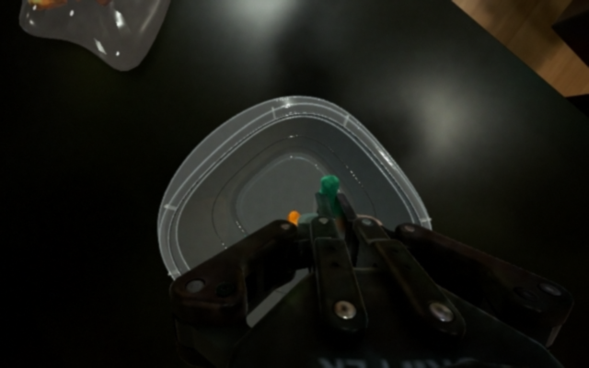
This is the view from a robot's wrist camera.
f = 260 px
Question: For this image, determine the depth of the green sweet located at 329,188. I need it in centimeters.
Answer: Depth: 15.8 centimeters.

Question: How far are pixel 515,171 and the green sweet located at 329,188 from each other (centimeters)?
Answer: Somewhere around 22.2 centimeters.

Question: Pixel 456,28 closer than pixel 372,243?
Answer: No

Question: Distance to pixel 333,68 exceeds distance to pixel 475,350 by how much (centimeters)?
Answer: It's 16.5 centimeters farther away.

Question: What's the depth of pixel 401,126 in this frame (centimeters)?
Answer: That's 24.2 centimeters.

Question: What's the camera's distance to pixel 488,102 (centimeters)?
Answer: 24.3 centimeters or so.

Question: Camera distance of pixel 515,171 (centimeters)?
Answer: That's 25.7 centimeters.

